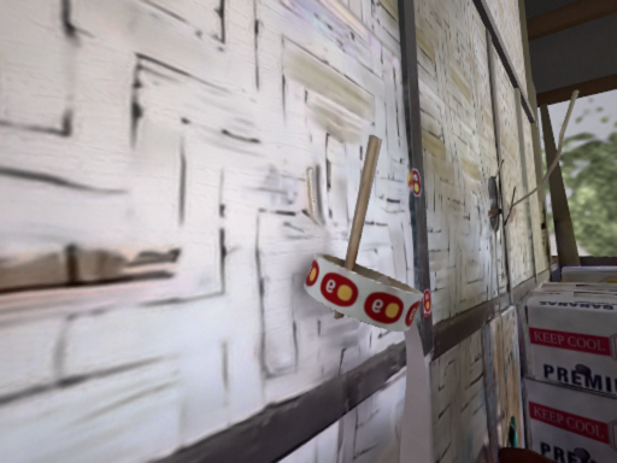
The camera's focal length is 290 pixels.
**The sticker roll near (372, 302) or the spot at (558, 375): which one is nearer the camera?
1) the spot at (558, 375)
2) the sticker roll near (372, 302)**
2

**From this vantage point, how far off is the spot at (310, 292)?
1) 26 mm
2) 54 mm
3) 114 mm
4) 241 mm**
4

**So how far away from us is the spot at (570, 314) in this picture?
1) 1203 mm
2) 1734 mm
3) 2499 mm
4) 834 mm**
4

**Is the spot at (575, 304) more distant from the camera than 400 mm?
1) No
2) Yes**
2

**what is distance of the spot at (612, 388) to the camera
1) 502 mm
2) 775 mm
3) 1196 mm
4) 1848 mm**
2

